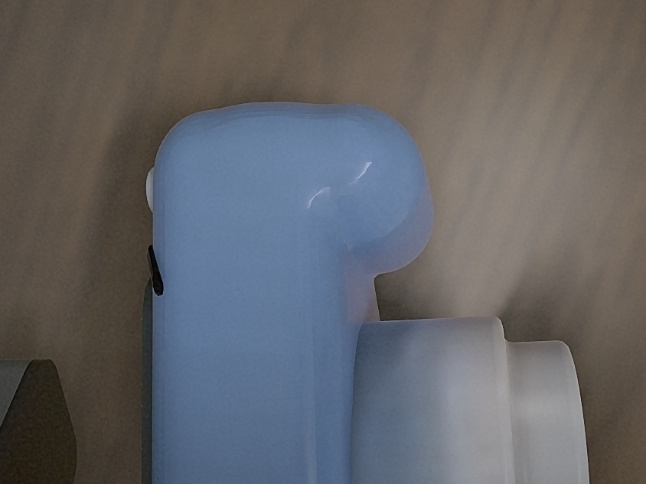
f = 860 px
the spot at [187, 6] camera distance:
14.4cm
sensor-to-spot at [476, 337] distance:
10.1cm
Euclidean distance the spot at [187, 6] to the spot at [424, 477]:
9.0cm
